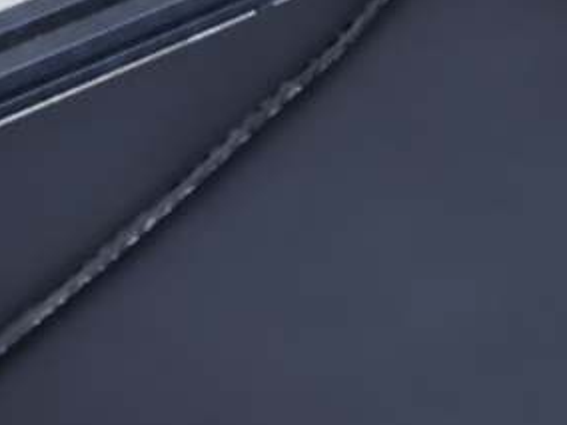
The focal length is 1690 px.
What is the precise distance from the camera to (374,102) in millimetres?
725

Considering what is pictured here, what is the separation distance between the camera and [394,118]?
2.366 ft

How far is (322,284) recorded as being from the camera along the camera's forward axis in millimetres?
670

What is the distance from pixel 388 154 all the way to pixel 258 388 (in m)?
0.12

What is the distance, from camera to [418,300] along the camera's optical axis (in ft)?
2.20

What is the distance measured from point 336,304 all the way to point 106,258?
0.297 feet

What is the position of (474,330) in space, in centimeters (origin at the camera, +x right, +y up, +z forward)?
(7.5, -4.7, 66.6)

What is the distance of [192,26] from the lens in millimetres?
735

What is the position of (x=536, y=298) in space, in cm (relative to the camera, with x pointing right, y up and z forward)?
(10.1, -3.5, 67.7)

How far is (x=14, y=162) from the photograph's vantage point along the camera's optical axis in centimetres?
68.7

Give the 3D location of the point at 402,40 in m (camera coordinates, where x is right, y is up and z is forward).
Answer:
(0.052, 0.076, 0.746)

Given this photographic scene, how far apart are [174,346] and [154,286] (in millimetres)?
27

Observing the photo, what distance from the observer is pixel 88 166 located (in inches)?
27.15

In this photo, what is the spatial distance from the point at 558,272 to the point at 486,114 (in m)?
0.08

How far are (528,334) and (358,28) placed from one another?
16.1 cm

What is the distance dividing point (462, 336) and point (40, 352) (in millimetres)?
162

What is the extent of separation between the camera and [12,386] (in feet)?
2.07

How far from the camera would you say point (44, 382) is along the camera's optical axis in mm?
633
